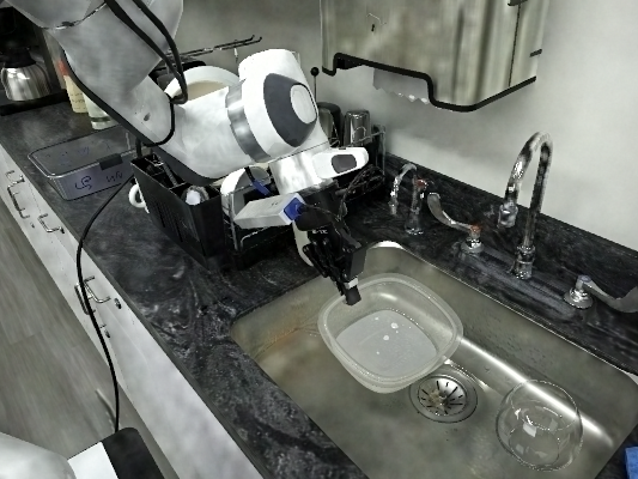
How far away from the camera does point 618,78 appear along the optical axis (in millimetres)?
703

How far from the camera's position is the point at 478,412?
33.05 inches

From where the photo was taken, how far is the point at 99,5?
338 mm

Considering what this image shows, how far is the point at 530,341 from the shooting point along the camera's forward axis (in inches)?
32.97

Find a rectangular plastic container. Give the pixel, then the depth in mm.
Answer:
[412, 329], 742 mm

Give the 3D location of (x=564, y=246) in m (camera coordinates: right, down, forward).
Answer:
(0.420, 0.011, 0.853)

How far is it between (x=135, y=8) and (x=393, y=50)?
0.465 m

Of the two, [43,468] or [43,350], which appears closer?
[43,468]

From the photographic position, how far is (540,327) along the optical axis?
0.809 m

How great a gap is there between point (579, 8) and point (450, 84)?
0.724 feet

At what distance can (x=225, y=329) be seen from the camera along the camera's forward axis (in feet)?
2.679

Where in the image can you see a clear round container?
(544, 438)

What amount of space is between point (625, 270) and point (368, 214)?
19.65 inches

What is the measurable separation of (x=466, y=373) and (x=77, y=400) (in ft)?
4.841

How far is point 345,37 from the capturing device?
805 mm

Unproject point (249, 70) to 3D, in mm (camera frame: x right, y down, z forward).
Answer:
(-83, -202, 600)

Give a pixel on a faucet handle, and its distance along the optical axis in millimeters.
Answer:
(621, 304), 721 millimeters

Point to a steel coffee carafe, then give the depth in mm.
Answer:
[23,83], 1762 mm

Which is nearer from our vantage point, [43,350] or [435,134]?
[435,134]

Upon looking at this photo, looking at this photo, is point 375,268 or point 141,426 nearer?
point 375,268

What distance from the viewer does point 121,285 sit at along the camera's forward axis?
0.928 meters
